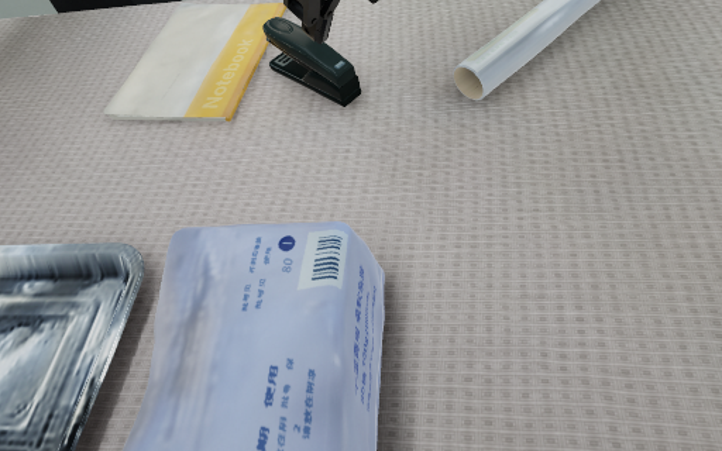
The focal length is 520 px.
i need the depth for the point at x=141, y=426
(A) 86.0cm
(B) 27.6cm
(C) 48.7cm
B
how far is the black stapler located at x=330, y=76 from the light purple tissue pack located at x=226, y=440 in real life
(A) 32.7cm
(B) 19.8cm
A
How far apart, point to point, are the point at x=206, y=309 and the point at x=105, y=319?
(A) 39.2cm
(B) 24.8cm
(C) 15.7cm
C
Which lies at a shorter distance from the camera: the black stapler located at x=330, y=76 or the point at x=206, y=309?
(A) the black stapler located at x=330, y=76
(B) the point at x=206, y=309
B
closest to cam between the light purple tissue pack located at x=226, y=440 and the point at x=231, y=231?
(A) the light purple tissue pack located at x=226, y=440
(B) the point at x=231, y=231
A
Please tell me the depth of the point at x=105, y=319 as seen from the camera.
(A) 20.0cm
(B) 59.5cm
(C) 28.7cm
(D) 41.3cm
D
